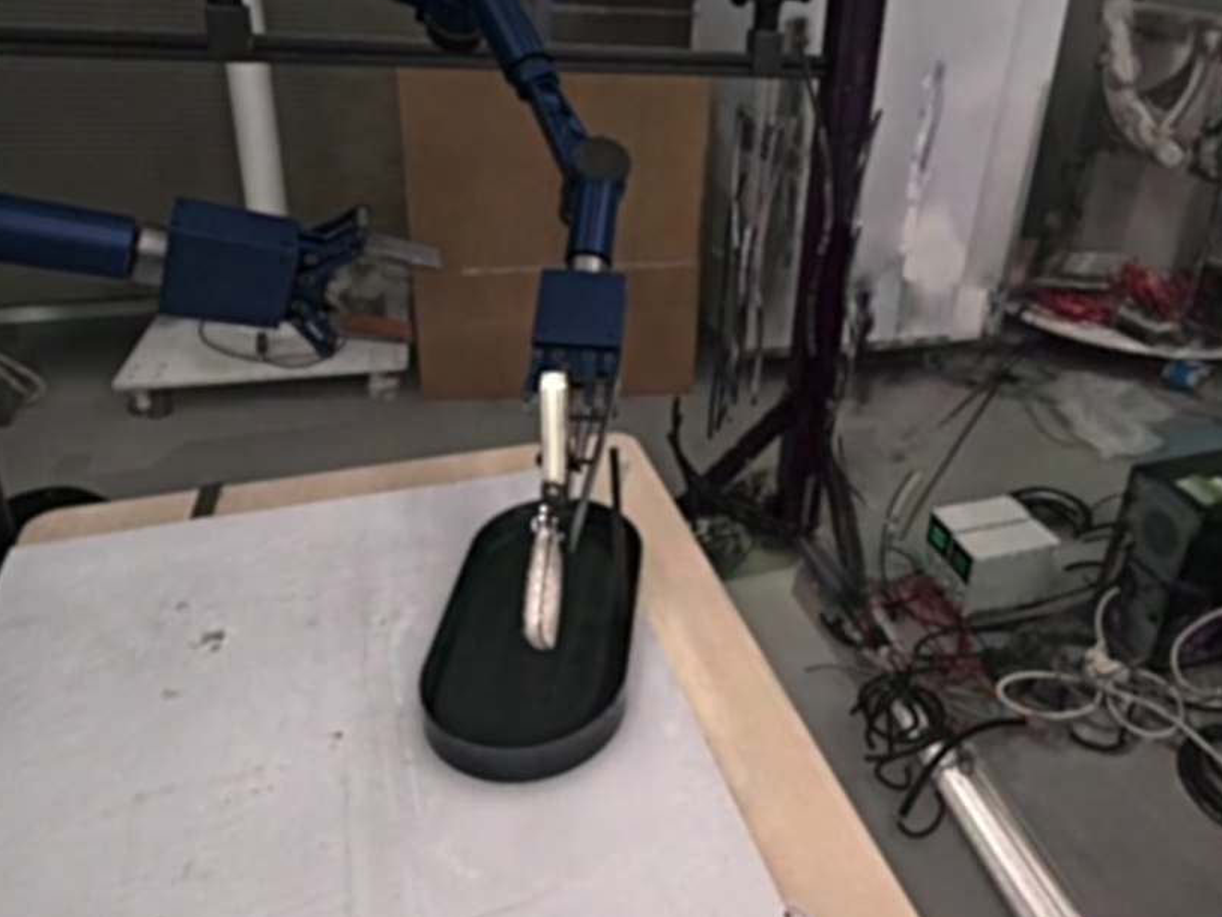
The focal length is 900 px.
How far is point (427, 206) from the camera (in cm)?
217.1
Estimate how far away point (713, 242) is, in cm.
256.3
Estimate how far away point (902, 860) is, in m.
1.274
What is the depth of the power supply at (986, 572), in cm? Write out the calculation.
Actual size ≈ 22.2 cm
Opposite edges: (943, 581), (1055, 559)
Size in pixels = sqrt((1055 - 943)^2 + (581 - 559)^2) = 114 px
Distance from the camera = focal length * actual size / size in pixels = 900 * 22.2 / 114 = 175.3 cm
